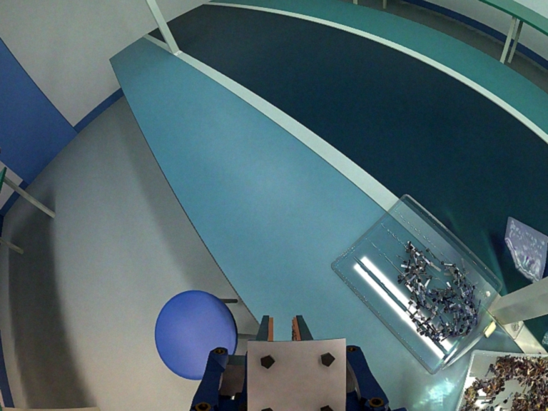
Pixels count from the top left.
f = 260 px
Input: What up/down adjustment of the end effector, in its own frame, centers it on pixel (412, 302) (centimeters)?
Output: Down 9.0 cm.
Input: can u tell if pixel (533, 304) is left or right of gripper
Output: Right.
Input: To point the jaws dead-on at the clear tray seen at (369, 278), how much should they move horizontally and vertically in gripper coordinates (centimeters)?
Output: Right 18.0 cm and down 4.9 cm.
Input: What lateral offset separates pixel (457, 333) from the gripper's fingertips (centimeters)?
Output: Right 33.8 cm.
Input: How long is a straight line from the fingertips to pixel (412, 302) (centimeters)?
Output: 36.3 cm.
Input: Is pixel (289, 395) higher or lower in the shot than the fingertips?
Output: Lower.
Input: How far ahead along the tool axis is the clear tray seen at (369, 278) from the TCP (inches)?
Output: 11.6 in.
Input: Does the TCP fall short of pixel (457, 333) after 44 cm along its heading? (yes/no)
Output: No.
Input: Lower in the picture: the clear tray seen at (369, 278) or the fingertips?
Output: The fingertips.
